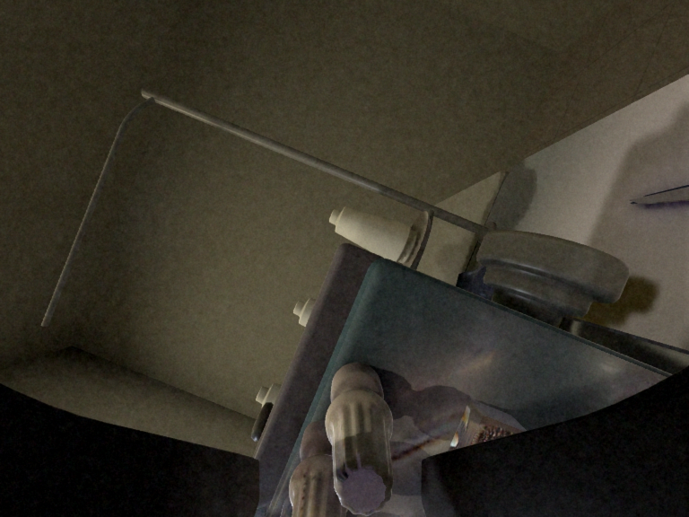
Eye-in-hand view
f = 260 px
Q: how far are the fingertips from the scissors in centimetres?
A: About 28.8 cm.
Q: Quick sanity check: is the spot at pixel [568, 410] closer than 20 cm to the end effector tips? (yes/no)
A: yes
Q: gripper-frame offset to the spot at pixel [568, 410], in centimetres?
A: It's 10.4 cm right, 1.1 cm down and 4.8 cm forward.
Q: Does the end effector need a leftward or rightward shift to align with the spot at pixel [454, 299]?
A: The answer is right.
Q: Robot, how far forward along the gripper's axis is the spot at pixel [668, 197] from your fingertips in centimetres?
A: Estimated 12.3 cm.
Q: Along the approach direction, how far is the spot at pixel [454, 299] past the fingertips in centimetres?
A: It's 4.9 cm.
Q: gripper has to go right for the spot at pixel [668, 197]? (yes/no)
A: yes
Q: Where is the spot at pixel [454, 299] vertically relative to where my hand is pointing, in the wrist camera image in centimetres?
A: Target offset 4.0 cm up.
